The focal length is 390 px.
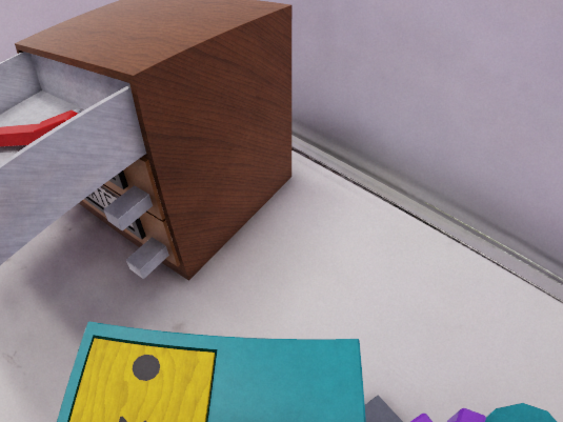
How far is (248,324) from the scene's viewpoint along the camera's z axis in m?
0.33

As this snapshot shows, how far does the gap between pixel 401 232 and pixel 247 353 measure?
277 millimetres

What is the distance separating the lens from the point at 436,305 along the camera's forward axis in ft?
1.09

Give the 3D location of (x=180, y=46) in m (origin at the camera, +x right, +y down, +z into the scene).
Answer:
(-0.071, -0.112, 0.248)

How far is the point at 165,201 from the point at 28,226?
0.365 feet

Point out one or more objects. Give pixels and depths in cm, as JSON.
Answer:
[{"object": "chest", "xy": [185, 134], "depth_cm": 27.9}]

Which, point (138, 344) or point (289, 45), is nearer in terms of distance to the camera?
point (138, 344)

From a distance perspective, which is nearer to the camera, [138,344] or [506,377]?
[138,344]

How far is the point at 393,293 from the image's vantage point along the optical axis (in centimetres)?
34.5

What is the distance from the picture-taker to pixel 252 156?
37.1 cm

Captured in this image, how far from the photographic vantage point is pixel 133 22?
30.4 cm

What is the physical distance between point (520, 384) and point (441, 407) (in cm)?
7.6

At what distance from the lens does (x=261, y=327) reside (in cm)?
32.5

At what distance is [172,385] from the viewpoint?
0.500 feet

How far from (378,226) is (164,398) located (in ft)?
1.00

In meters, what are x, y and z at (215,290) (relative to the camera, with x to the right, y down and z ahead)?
(-0.061, 0.074, 0.352)

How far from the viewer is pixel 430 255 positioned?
0.38 metres

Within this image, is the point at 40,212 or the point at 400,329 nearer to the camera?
the point at 40,212
